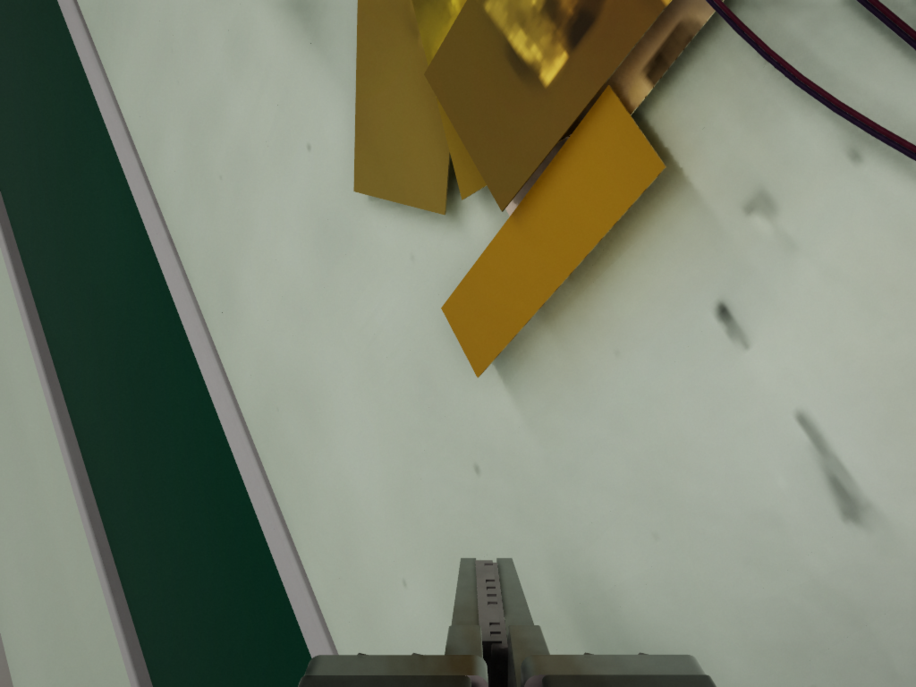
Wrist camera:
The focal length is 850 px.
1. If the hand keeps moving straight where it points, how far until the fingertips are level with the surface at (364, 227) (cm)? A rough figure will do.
12
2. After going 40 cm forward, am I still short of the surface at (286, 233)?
no
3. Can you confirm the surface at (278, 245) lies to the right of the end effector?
no
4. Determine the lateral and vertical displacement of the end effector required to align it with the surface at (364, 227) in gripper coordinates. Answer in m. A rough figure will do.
left 0.04 / up 0.09
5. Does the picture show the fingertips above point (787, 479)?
no
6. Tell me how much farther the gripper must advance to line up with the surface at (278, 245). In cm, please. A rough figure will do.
17
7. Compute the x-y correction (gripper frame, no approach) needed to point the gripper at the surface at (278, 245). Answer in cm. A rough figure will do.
left 8 / up 8
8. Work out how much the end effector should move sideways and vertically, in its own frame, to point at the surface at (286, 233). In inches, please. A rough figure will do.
left 3 / up 3
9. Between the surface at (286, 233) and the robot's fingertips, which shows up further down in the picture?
the robot's fingertips
